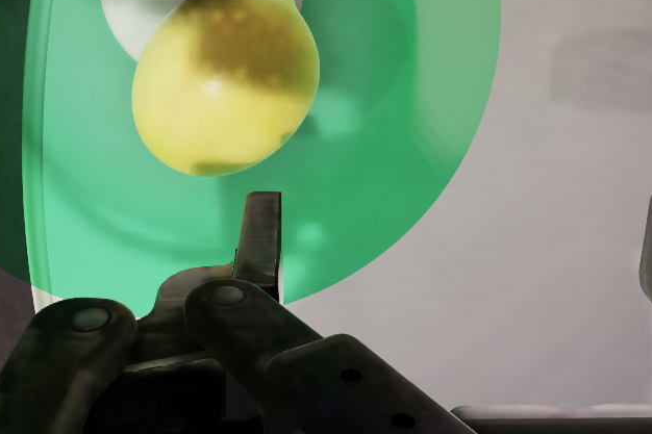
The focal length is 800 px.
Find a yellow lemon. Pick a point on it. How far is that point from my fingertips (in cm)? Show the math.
Where the fingertips would meet: at (455, 216), depth ≈ 16.9 cm
Yellow lemon: at (194, 118), depth ≈ 21.9 cm
Ahead = object depth - fingertip depth = 21.9 - 16.9 = 5.0 cm
Right of the fingertips ≈ -6.2 cm
Down from the fingertips ≈ -2.2 cm
Distance = √(ahead² + right² + down²) = √(5.0² + (-6.2)² + (-2.2)²) = 8.3 cm
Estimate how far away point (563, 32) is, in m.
0.28
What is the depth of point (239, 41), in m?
0.22
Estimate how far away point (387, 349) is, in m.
0.31
